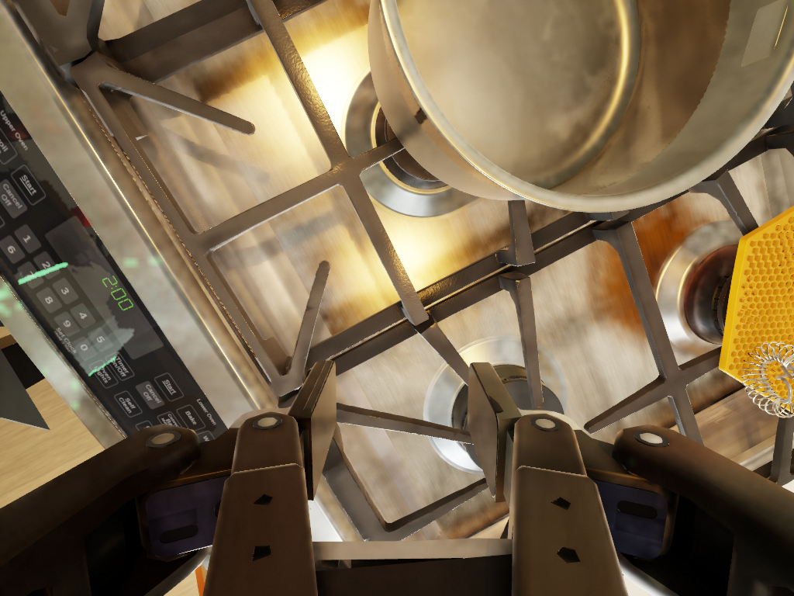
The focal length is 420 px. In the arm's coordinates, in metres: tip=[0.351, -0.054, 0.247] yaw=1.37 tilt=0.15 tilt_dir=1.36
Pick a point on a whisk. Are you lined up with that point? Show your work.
Whisk: at (788, 375)
Where the gripper would land: (359, 279)
Gap right in the image ≈ 0.278 m
Gap up in the image ≈ -0.052 m
Image right, in the arm's axes = (cos(yaw), sin(yaw)) = (cos(1.37), sin(1.37)) = (0.199, 0.980)
Image up, in the arm's axes = (-sin(yaw), cos(yaw)) = (-0.980, 0.199)
Move = gap right × image right + gap up × image up = 0.278 × (0.199, 0.980) + (-0.052) × (-0.980, 0.199) = (0.106, 0.262) m
New position = tip + move = (0.351, -0.054) + (0.106, 0.262) = (0.457, 0.208) m
Length of the move = √(0.106² + 0.262²) = 0.283 m
Lined up (within 0.02 m)? 0.283 ≥ 0.02, so no
